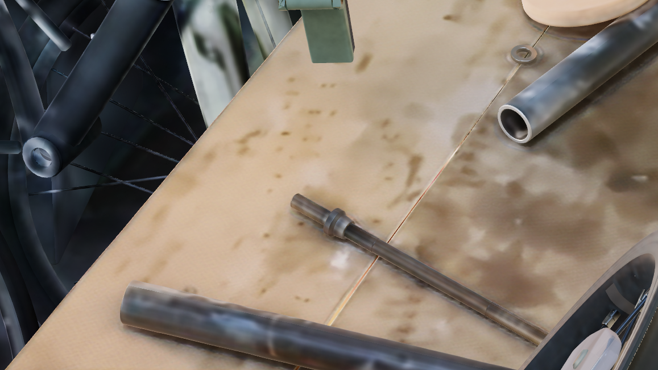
**Question:** What's the distance from my viewpoint to the dark axle at <373, 244>? Don't use digits.
**Answer:** Five feet.

**Question:** What depth would a depth sensor at the camera report for the small washer at <522, 60>? Don't use digits.
**Answer:** Six feet.

**Question:** how far away is the spot at <318, 84> from the camera in this shot
Don't use digits.
**Answer:** Six feet.

